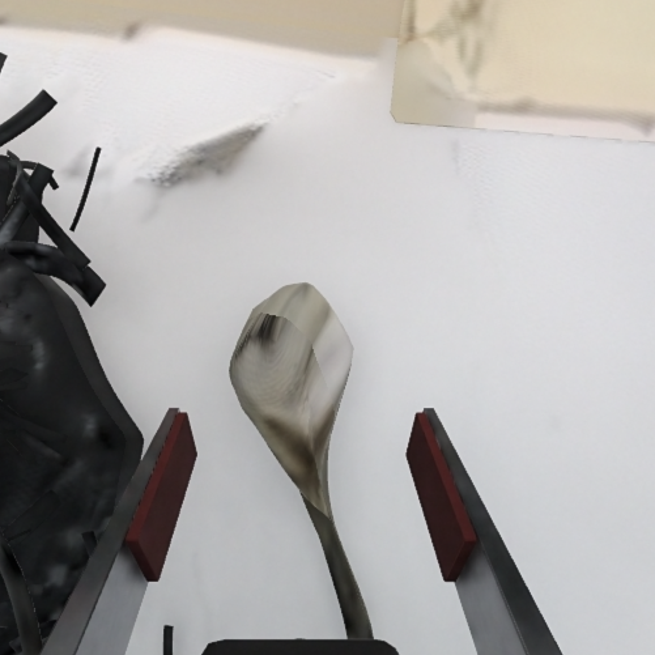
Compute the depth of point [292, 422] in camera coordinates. about 0.132 meters
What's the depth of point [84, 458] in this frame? about 0.133 meters
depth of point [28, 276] about 0.155 meters
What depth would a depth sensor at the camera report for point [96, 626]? about 0.068 meters
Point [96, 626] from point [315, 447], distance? about 0.084 meters
